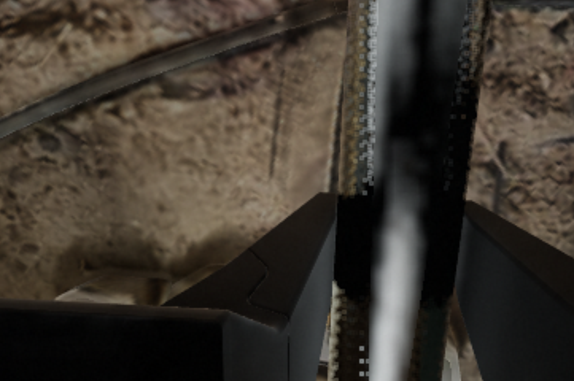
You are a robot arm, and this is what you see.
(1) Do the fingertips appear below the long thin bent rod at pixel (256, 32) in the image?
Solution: yes
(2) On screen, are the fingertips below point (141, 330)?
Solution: no
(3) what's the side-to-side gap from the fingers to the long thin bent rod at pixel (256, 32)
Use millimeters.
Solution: 48 millimeters to the left
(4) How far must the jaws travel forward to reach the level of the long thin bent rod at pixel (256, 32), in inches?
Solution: 4.9 inches
